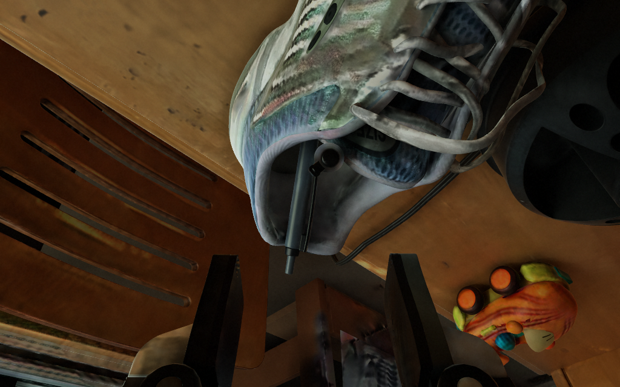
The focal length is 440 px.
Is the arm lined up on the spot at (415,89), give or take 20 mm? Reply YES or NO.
NO

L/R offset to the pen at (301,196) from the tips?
The left-right offset of the pen at (301,196) with respect to the end effector is 5 mm to the left.

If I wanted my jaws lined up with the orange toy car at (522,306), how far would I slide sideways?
Relative to the jaws, the side-to-side position of the orange toy car at (522,306) is 201 mm to the right.

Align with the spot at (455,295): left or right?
Compared with the jaws, the spot at (455,295) is off to the right.

